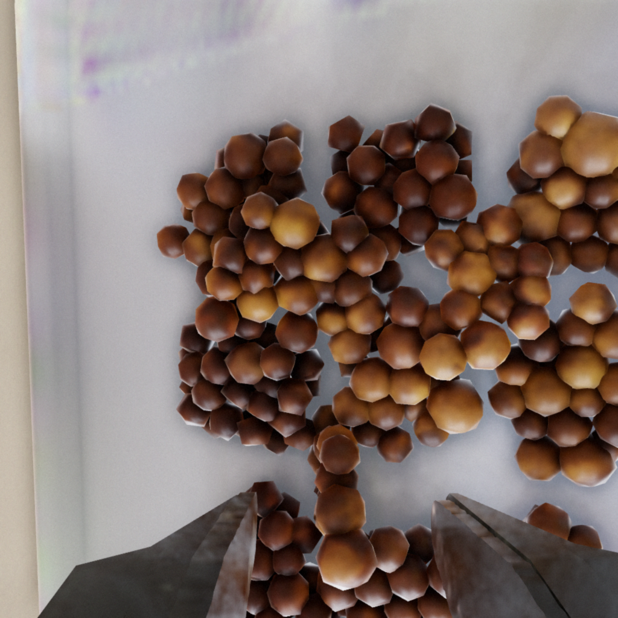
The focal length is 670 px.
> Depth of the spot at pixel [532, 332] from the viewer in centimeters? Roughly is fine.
10 centimeters.
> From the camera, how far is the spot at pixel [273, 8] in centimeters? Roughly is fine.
12 centimeters.
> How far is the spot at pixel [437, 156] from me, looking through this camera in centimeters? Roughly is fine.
10 centimeters.
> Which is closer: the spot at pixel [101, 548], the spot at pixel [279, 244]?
The spot at pixel [279, 244].
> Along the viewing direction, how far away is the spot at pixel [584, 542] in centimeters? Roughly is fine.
10 centimeters.
